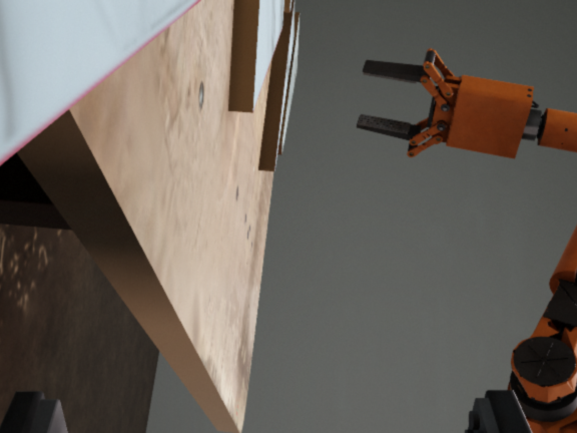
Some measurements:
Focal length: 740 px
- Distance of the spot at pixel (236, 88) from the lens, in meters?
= 0.482
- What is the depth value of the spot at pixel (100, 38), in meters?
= 0.161
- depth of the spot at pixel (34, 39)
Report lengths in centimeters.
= 12.6
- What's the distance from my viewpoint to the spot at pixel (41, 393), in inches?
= 4.8
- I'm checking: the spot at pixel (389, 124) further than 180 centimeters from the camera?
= No
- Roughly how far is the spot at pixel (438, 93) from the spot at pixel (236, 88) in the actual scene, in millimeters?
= 426
